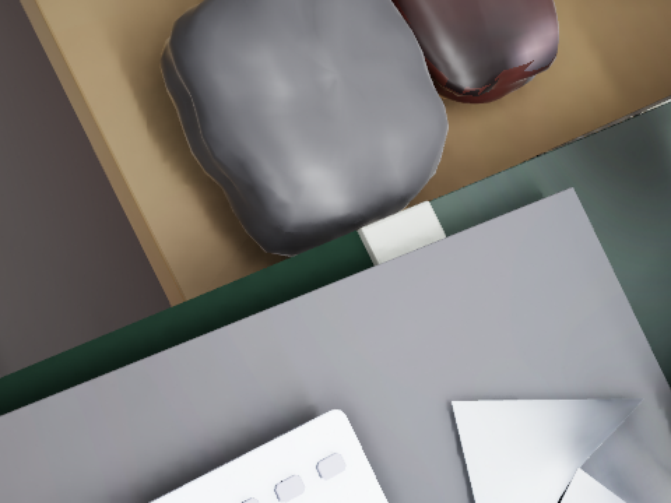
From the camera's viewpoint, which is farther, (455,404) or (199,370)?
(455,404)

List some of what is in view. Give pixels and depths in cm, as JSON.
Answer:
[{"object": "silver-white folded sheet", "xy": [509, 447], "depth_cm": 50.1}, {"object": "key caps", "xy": [295, 488], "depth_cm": 43.6}]

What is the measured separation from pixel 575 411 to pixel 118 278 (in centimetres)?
31.0

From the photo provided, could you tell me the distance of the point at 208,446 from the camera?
450 millimetres

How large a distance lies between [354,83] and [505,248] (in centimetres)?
12.4

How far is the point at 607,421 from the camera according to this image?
52.8cm

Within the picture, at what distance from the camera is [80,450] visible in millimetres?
429

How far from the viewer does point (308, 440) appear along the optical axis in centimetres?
44.7

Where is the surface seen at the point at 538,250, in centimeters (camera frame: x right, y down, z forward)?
(11.0, 0.0, 54.8)

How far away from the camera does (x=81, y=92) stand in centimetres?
57.9

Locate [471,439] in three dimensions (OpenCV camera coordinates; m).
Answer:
(0.066, 0.091, 0.495)

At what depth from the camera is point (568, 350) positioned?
0.537m

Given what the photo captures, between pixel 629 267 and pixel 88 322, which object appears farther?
pixel 88 322

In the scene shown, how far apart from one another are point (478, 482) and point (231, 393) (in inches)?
5.06

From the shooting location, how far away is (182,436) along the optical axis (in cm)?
44.7

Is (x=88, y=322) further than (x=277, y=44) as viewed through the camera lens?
Yes

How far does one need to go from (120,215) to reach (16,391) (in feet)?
0.621

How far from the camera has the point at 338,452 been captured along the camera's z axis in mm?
451
